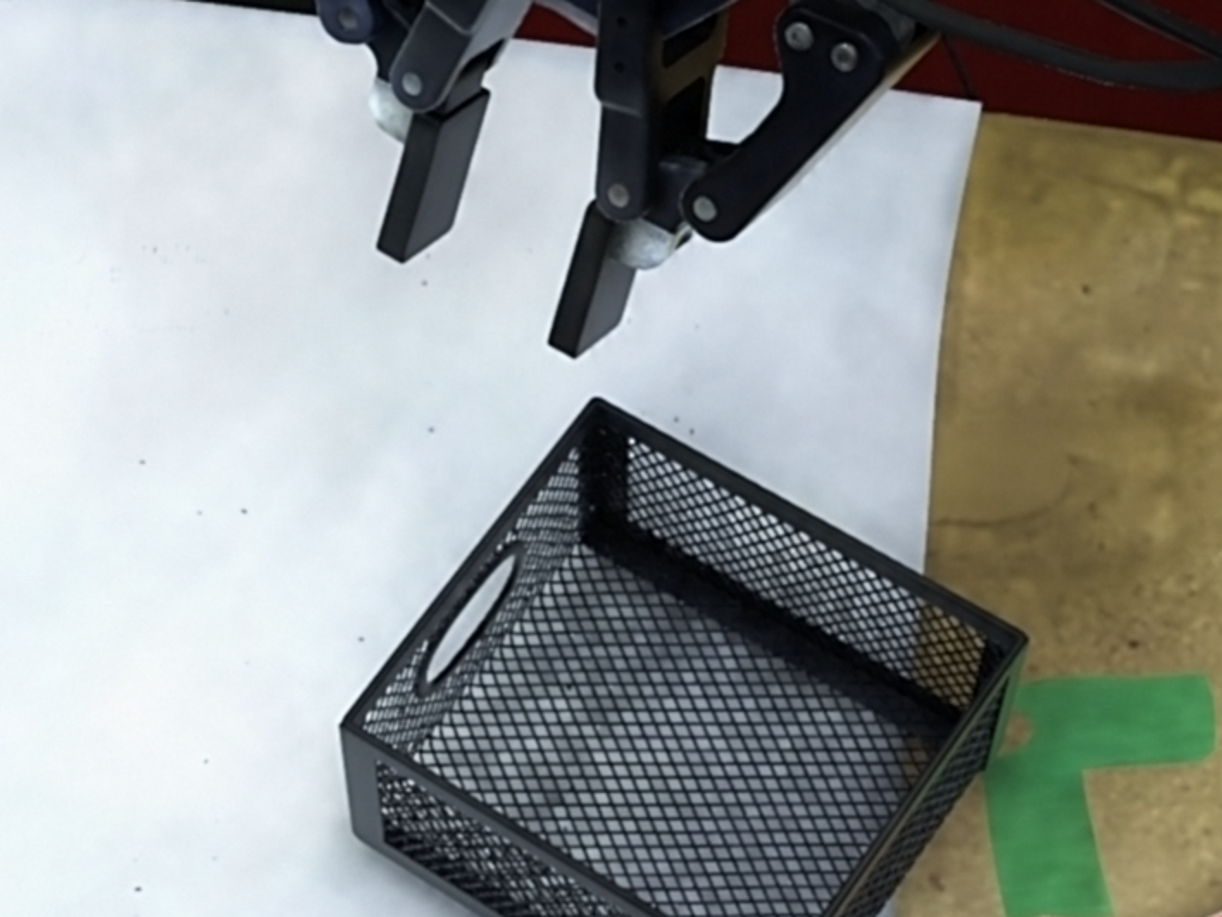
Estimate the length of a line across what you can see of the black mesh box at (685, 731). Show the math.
Actual span ~ 11.8 cm
Edge pixels: (448, 581), (906, 872)
Apparent span = sqrt((906 - 448)**2 + (872 - 581)**2) = 543 px
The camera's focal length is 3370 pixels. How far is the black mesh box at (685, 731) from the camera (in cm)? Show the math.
Distance = focal length * actual span / apparent span = 3370 * 11.8 / 543 = 73.2 cm
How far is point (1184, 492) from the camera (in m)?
0.795
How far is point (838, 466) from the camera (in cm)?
80.8
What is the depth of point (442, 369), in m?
0.831
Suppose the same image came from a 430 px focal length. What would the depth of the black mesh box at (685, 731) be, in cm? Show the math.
Distance = focal length * actual span / apparent span = 430 * 11.8 / 543 = 9.3 cm
